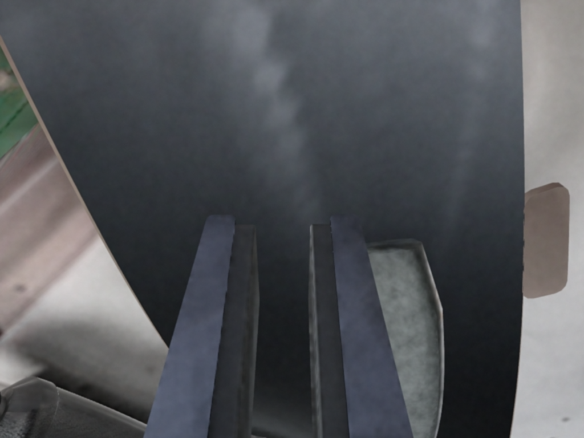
How much further along its pointing direction must the tool tip go to reach the level of the point at (264,239)? Use m. Round it.
0.04 m
My fingers vs the point at (133,25): how far apart, left to right?
A. 0.03 m right
B. 0.03 m left
B
Please report the left/right offset of the point at (143,144) from the gripper.
A. 0.03 m left
B. 0.03 m right
A
How far away along the pointing direction is the point at (143,144) from the gripper fingertips?
A. 0.02 m
B. 0.03 m
B
